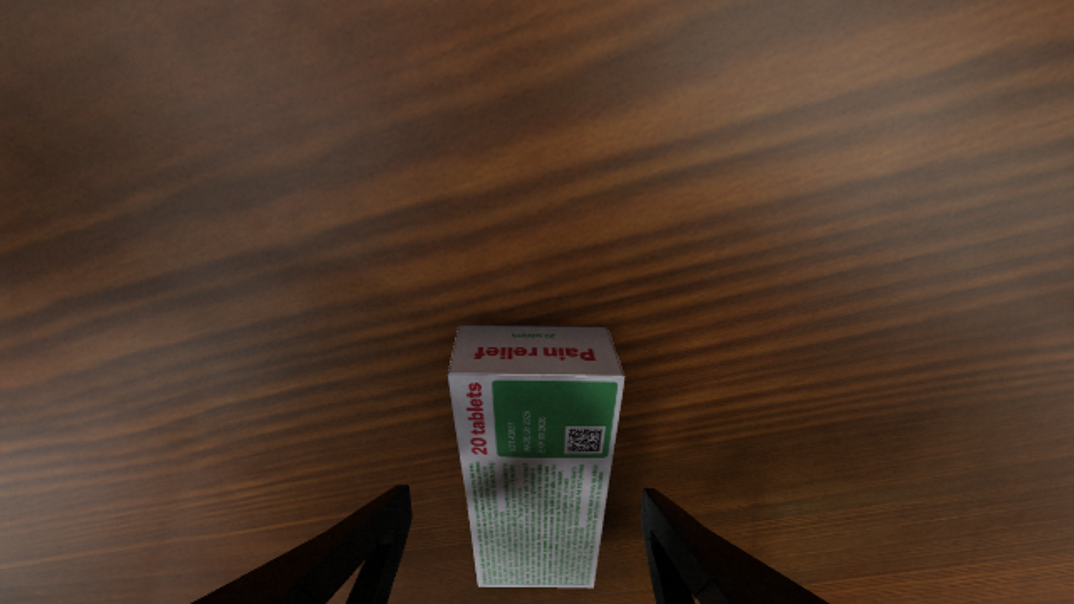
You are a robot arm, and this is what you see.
How far should the jaws open to grab the white box near x=534, y=410?
Looks like 4.9 cm.

What's the camera depth reading for the white box near x=534, y=410?
Around 11.7 cm.

